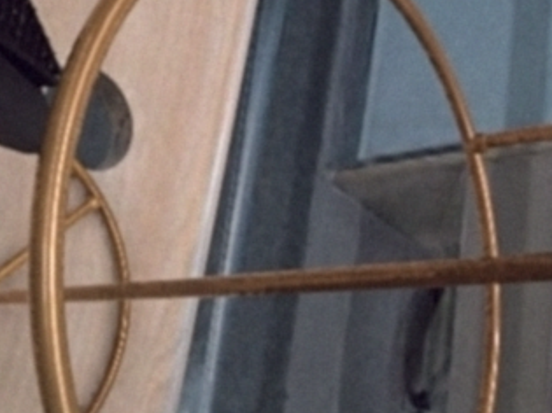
What's the range from the camera to the surface at 193,79 (inches)? -> Looks like 14.7 in.
Is the distance from the camera to the surface at 470,293 smaller than the distance from the camera to the surface at 42,163? Yes or no? -> No.
Of the two, the surface at 23,210 and the surface at 35,214, which is closest to the camera? -> Looks like the surface at 35,214.
How far from the camera would you say the surface at 181,245 is (inches)? -> Estimated at 13.9 in.
camera to the surface at 417,20 distance pls
Report lengths in inches. -> It's roughly 7.2 in from the lens.
How far apart, point to point, are the surface at 417,20 and the surface at 193,79 (inches)? -> I get 8.2 in.
